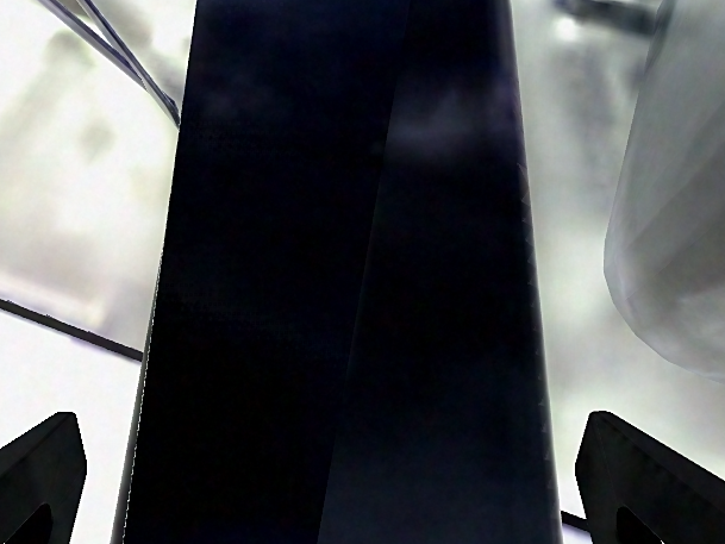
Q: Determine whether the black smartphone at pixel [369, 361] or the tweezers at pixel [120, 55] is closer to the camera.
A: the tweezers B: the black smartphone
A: B
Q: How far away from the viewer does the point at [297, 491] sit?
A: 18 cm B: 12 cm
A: B
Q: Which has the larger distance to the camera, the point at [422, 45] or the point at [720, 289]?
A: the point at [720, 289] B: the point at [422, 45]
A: B
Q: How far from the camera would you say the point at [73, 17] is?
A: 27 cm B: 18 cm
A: B
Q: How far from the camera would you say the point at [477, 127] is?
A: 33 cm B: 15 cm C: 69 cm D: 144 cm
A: B
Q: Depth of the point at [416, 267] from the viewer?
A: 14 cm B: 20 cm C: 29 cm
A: A
